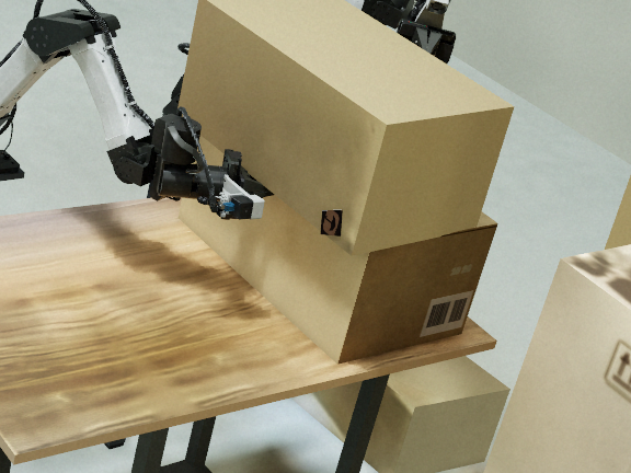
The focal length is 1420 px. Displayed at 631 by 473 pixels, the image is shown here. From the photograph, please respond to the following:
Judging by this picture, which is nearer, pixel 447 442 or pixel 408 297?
pixel 408 297

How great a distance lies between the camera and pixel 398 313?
7.640 feet

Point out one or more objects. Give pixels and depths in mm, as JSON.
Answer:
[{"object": "carton", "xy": [260, 69], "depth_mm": 2270}]

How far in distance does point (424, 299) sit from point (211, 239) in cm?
41.6

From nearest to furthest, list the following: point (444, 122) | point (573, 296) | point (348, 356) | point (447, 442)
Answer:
point (573, 296)
point (444, 122)
point (348, 356)
point (447, 442)

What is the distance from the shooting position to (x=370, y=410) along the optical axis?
2492mm

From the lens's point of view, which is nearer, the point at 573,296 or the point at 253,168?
the point at 573,296

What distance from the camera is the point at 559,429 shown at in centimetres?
193.2

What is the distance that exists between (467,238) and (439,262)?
0.203 ft

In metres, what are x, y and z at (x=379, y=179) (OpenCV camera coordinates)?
(0.095, -0.085, 2.117)

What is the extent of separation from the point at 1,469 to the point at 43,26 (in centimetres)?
82.0

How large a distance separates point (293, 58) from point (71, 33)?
0.359m

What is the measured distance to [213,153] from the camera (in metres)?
2.491

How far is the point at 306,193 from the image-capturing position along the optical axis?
222.9 centimetres

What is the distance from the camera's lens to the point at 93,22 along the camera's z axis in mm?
2297

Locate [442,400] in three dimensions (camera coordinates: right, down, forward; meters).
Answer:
(0.289, 0.374, 3.255)

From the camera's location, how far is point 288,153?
2248mm

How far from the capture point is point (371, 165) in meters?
2.103
